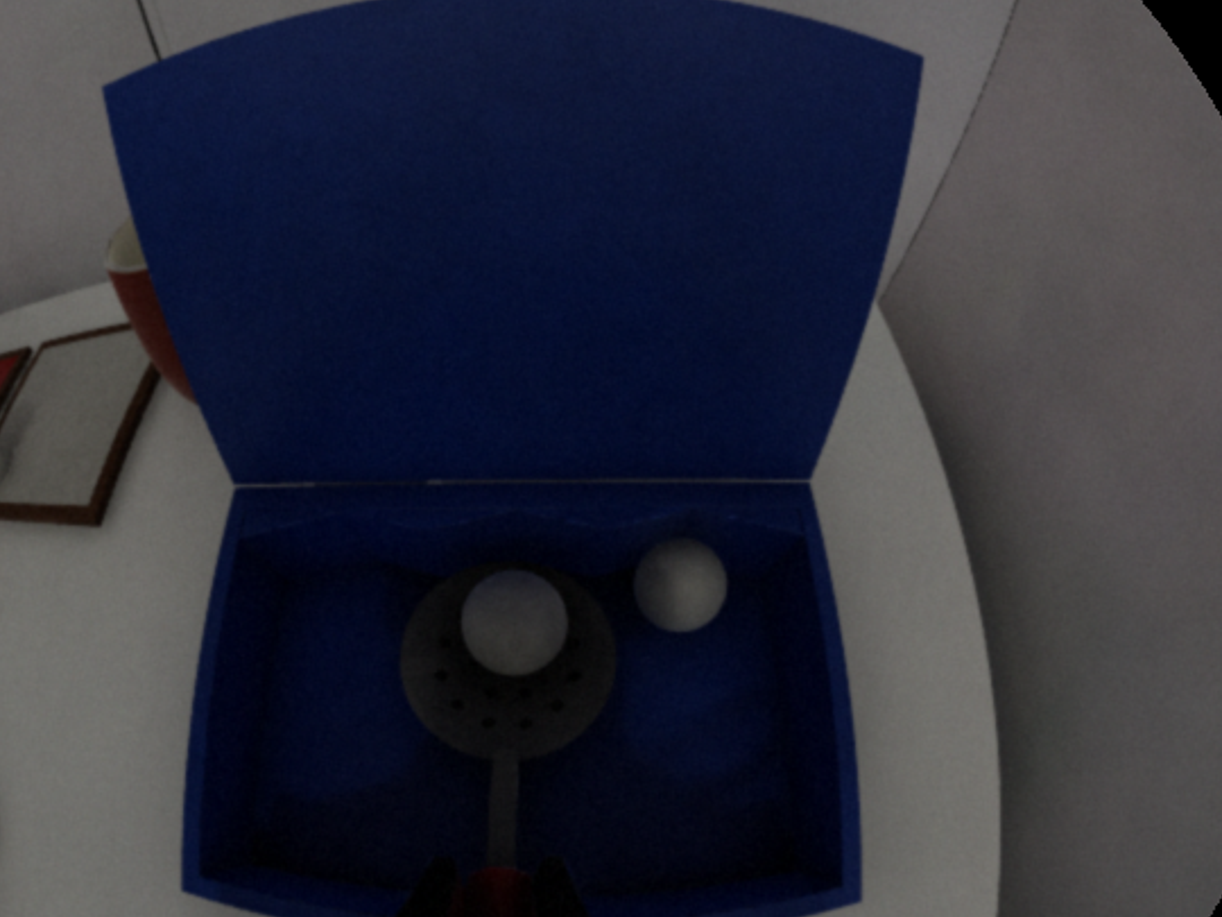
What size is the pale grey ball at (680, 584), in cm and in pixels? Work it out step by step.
Physical size ≈ 2.6 cm
Edge pixels: (680, 538), (680, 631)
Size in pixels = 631 - 538 = 93 px
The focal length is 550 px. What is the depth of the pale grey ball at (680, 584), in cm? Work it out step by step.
Distance from the camera = focal length * physical size / size in pixels = 550 * 2.6 / 93 = 15.4 cm
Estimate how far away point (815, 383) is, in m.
0.12
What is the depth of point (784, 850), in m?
0.12
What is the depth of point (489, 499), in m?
0.14
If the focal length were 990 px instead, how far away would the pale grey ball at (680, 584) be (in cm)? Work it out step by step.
Distance from the camera = focal length * physical size / size in pixels = 990 * 2.6 / 93 = 27.7 cm
